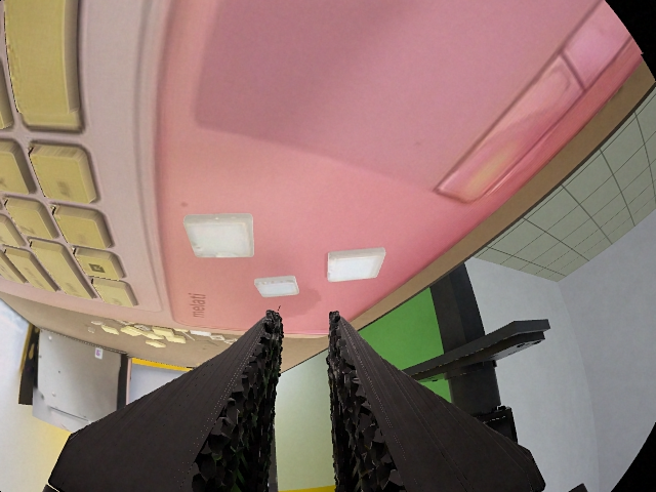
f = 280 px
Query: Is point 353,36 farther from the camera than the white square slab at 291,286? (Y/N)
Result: N
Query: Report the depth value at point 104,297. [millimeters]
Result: 83 millimeters
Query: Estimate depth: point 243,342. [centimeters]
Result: 6.4 centimeters
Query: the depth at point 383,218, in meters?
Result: 0.066 meters
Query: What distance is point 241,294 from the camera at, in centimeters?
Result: 9.3 centimeters
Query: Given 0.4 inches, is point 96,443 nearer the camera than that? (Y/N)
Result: N
